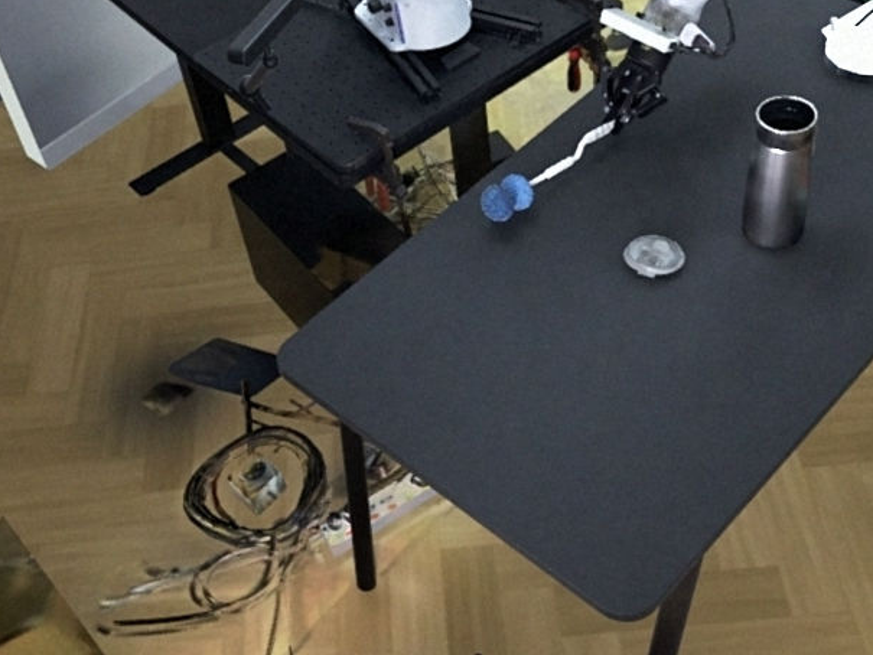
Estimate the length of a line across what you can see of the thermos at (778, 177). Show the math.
True size ≈ 23.9 cm
Edges: (769, 249), (789, 96)
Size in pixels = √((789 − 769)² + (249 − 96)²) = 154 px
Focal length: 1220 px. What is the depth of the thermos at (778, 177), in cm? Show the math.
Depth = focal length × true size / size in pixels = 1220 × 23.9 / 154 = 189.3 cm
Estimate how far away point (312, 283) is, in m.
2.563
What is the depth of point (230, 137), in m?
3.363
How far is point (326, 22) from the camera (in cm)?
231.2
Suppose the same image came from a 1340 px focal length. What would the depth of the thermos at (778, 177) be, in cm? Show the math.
Depth = focal length × true size / size in pixels = 1340 × 23.9 / 154 = 208.0 cm
